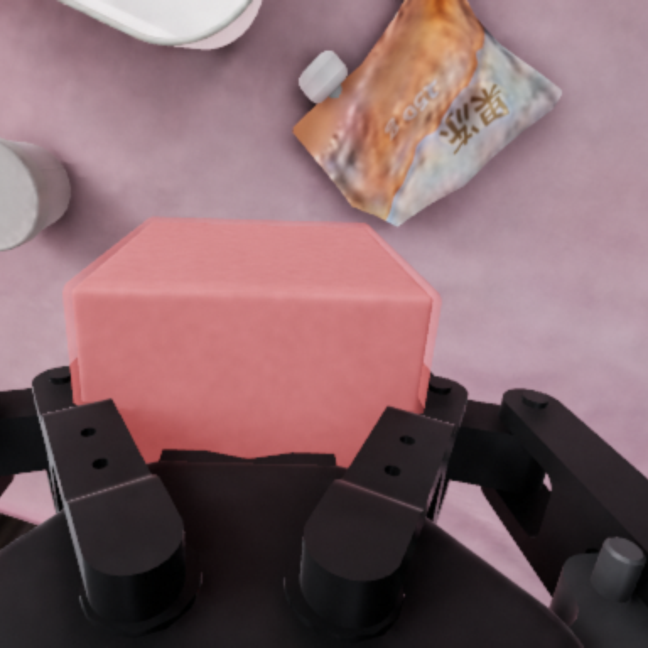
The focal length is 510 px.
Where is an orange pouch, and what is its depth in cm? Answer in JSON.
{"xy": [431, 97], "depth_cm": 23.9}
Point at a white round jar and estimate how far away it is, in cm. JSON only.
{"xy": [56, 210], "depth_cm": 27.8}
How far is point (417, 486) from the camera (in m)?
0.073
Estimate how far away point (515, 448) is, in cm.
10.4
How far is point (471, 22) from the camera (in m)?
0.241
